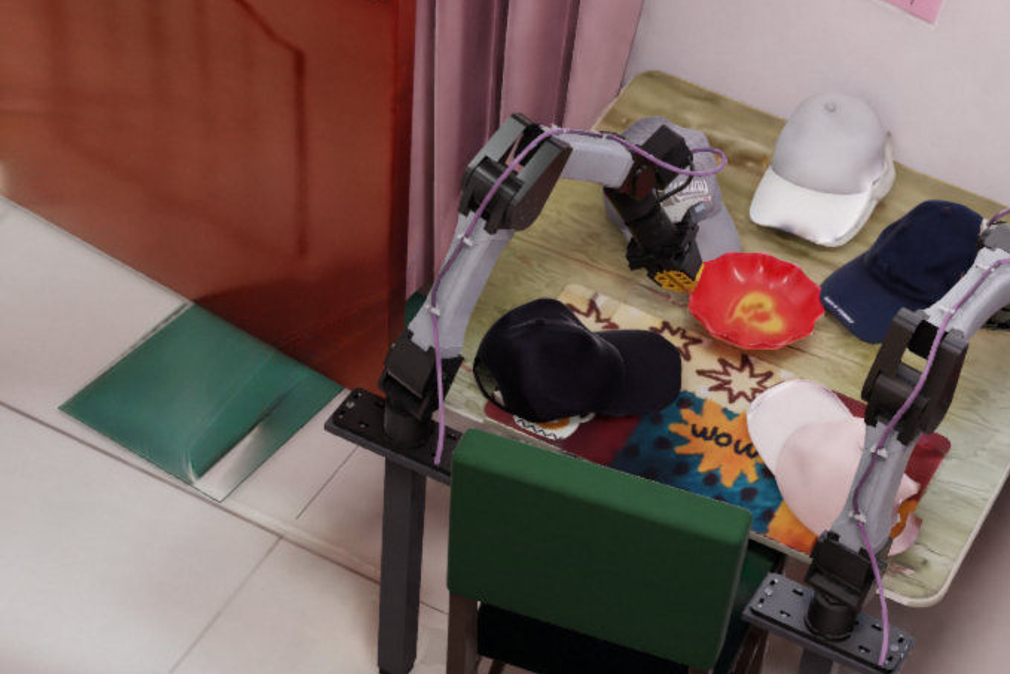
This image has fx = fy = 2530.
The black baseball cap located at [586, 372] sits 3.40 m from the camera.
Measured across, the light grey cap located at [836, 134] comes to 0.16 m.
The camera's distance to the red scalloped dish comes out to 3.61 m.
